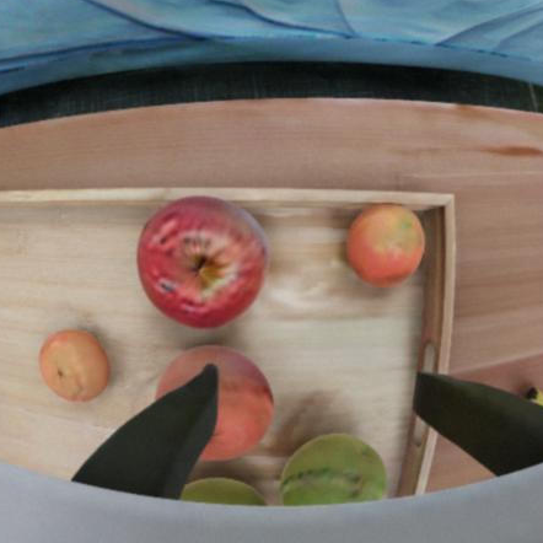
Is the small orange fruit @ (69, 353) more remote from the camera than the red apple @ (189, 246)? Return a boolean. true
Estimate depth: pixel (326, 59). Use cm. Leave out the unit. 53.9
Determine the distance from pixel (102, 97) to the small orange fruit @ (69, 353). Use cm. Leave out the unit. 69.4
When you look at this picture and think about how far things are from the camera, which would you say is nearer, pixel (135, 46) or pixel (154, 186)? pixel (154, 186)
